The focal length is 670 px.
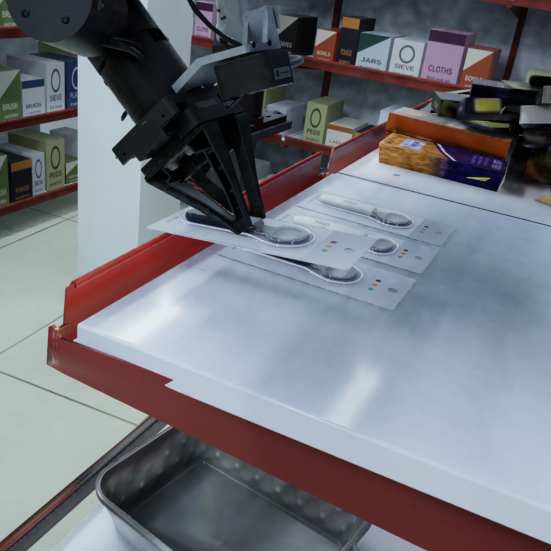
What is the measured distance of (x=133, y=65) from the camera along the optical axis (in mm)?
477

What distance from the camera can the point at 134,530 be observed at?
66.8cm

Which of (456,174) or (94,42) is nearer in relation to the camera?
(94,42)

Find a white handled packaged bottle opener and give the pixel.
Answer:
(409, 228)

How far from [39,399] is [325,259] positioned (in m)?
1.827

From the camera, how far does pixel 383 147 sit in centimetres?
92.5

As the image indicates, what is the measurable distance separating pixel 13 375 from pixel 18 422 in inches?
9.71

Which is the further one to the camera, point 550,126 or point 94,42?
point 550,126

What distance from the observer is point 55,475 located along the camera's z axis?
1793 millimetres

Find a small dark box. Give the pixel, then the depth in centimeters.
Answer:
(449,100), 99.3 centimeters

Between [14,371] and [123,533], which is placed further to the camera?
[14,371]

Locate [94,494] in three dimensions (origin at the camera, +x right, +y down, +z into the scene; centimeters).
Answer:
(-47.4, 57.3, 175.1)

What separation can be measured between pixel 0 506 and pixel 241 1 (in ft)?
4.624

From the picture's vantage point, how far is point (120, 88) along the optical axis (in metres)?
0.487

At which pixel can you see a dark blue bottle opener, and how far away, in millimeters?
(290, 235), 492 millimeters

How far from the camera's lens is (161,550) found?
0.630 metres

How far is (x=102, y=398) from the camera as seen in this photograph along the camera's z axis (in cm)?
212.0

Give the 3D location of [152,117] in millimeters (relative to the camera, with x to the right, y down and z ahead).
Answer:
(-83, -107, 456)

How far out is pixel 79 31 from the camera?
411 mm

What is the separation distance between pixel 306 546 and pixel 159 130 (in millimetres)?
492
